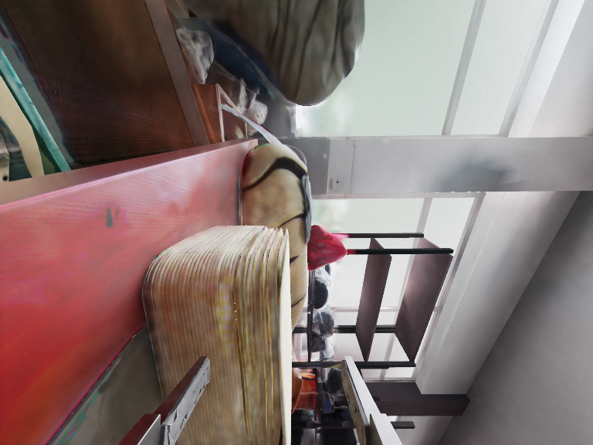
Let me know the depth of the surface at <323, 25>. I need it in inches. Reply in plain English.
25.6 inches.

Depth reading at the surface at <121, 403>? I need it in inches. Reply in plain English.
Roughly 5.5 inches.

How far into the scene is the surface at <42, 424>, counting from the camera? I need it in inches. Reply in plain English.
Roughly 3.9 inches.

